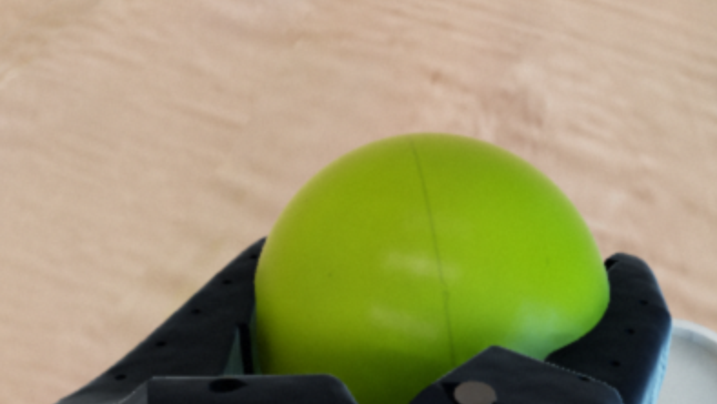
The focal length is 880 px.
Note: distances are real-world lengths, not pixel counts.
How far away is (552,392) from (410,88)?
206 millimetres

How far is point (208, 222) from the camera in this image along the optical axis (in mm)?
283

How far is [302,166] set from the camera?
0.289m

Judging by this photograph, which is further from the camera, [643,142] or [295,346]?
[643,142]

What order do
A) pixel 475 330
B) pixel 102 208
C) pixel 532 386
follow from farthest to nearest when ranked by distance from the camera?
pixel 102 208 > pixel 475 330 > pixel 532 386

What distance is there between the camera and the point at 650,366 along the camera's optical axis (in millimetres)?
128

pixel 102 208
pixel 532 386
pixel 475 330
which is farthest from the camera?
pixel 102 208

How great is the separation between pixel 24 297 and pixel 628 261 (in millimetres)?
194

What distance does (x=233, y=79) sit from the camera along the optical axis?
0.982 feet

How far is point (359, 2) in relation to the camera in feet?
1.011

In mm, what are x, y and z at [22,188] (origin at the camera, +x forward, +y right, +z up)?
(288, -110, 5)

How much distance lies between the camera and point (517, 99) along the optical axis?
11.61 inches

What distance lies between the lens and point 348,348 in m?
0.128

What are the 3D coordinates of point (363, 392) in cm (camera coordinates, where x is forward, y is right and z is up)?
(12.8, 0.1, -2.7)

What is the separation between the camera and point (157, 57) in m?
0.303

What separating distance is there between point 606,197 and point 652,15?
71 millimetres

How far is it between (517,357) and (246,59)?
8.37 inches

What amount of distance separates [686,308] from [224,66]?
0.171 metres

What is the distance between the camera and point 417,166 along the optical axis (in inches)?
5.37

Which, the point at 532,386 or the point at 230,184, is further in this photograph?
the point at 230,184

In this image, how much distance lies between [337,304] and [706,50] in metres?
0.221

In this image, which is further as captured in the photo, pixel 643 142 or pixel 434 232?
pixel 643 142

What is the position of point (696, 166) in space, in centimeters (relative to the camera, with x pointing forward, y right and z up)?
(28.6, 11.1, 1.2)
